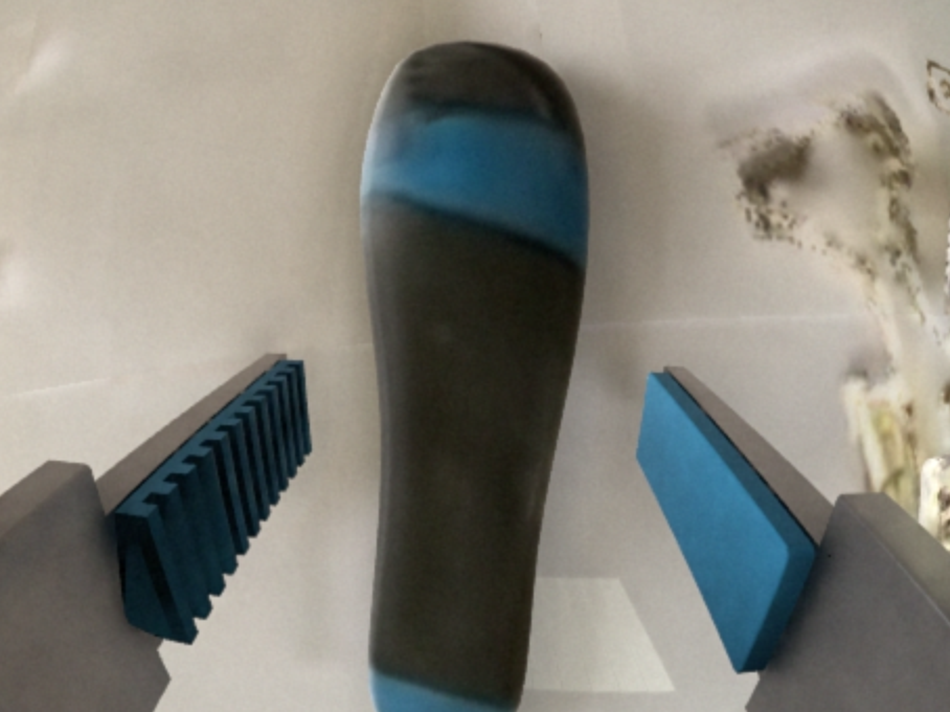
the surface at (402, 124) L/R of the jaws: left
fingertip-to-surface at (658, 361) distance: 1.6 in
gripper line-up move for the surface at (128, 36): left: 3.5 in / up: 3.3 in
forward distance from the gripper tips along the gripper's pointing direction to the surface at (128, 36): 1.6 in
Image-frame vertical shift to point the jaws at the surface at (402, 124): up
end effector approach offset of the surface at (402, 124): 0.7 in
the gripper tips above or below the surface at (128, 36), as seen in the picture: below
